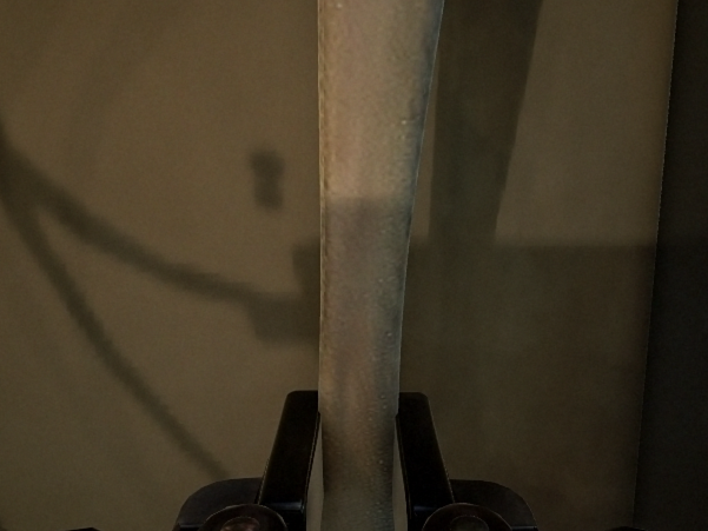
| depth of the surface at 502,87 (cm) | 14 |
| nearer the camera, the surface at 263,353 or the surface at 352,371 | surface at 352,371 |
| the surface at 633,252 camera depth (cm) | 17 |
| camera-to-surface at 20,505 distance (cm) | 18 |
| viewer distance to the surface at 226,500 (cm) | 9 |
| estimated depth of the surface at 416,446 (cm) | 10 |
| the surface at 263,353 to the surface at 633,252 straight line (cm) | 11 |
